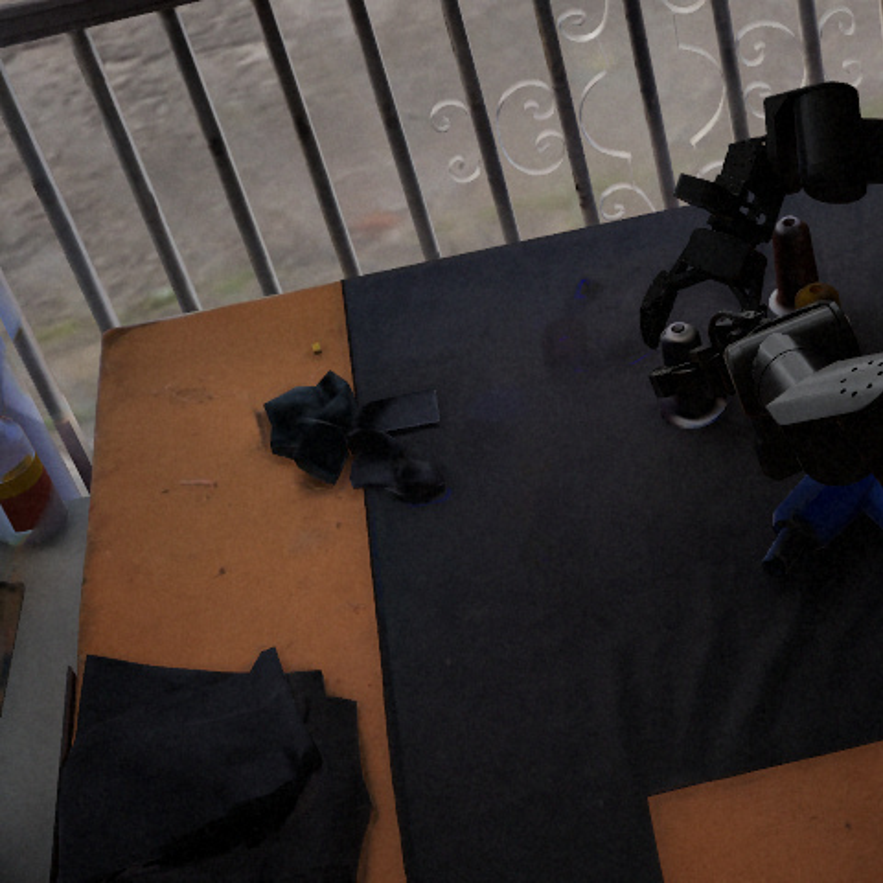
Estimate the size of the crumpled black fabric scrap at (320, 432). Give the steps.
Actual size ≈ 10.7 cm
Edges: (277, 454), (358, 414)
Apparent size = √((358 - 277)² + (454 - 414)²) = 90 px
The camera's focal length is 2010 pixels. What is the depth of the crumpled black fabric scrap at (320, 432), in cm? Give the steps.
Distance = focal length × actual size / apparent size = 2010 × 10.7 / 90 = 239.0 cm
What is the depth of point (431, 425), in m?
2.42
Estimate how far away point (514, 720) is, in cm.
206.3
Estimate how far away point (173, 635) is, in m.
2.22
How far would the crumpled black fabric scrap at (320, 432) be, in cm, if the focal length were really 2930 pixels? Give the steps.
Distance = focal length × actual size / apparent size = 2930 × 10.7 / 90 = 348.3 cm
